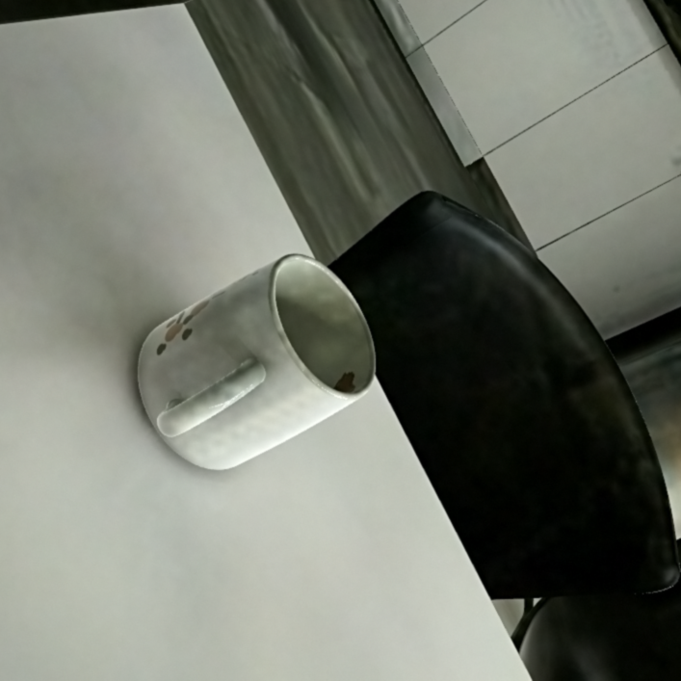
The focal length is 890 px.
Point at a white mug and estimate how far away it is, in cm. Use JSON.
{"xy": [222, 407], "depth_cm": 42.4}
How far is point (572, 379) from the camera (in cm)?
94.3
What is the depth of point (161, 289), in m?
0.558
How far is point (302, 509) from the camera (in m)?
0.568
